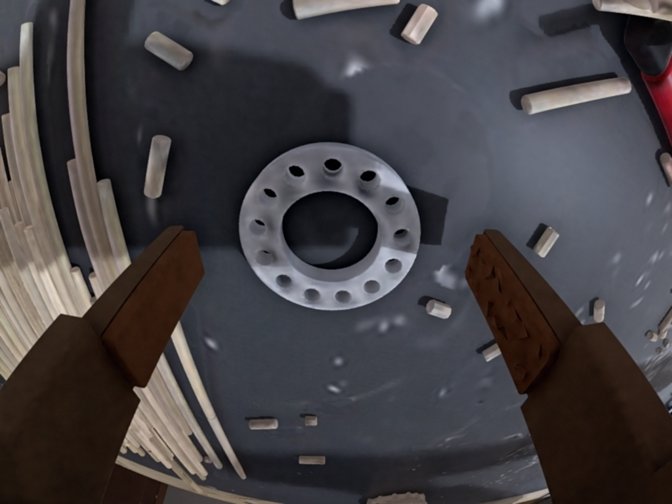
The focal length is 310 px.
From where the picture was taken, point x=332, y=256 is about 8.3 centimeters away.
From where the picture was taken, the wooden stick @ x=115, y=226 is about 7.4 centimeters away.
Along the camera's viewing axis, the stick offcut @ x=176, y=51 is 5.1 centimeters out.
Taking depth into account, the wooden stick @ x=115, y=226 and the stick offcut @ x=176, y=51 are 5.2 centimeters apart.
Measured from the camera, point x=448, y=102 is 6.2 centimeters away.
From the look of it, point x=158, y=390 is 11.8 centimeters from the camera.
Of point x=501, y=14 and point x=218, y=238, the more distant from the viewpoint is point x=218, y=238.
From the viewpoint of this photo, point x=130, y=0 is 4.6 centimeters away.
